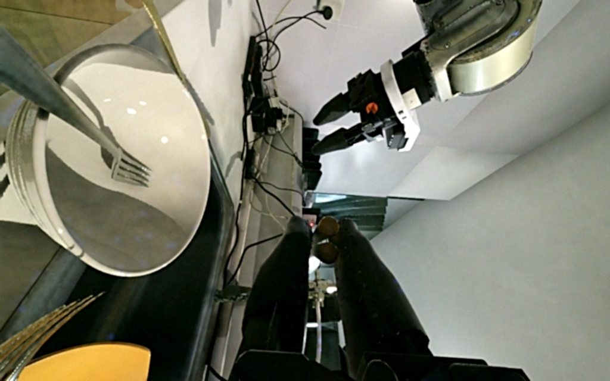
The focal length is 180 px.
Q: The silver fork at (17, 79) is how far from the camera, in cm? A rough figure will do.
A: 6 cm
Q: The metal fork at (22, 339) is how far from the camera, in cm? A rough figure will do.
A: 7 cm
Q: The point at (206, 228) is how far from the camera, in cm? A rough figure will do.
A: 54 cm
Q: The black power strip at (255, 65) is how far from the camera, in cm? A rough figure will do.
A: 71 cm
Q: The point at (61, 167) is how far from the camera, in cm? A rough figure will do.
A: 13 cm
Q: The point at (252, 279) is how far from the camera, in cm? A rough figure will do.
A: 63 cm
